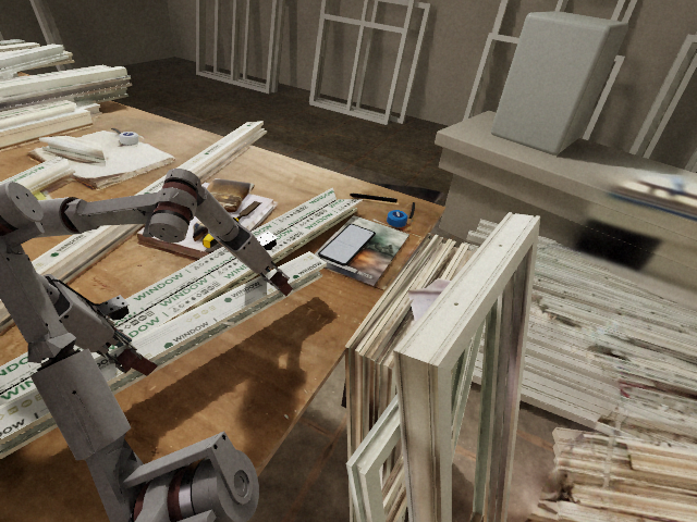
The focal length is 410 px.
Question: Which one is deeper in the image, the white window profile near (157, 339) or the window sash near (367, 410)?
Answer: The window sash

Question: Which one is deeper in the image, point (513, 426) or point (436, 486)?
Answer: Point (513, 426)

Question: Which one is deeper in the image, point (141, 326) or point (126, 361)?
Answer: Point (141, 326)

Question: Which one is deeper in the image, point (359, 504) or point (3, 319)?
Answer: Point (3, 319)

